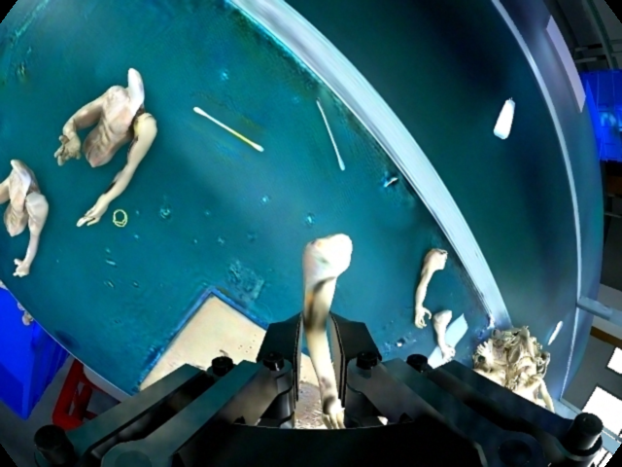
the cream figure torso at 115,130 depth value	5 inches.
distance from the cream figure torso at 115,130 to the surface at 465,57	16 inches.
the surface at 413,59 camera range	9 inches.
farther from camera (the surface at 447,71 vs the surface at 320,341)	The surface at 447,71.
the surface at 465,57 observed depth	10 inches.
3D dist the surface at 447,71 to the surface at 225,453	15 inches.
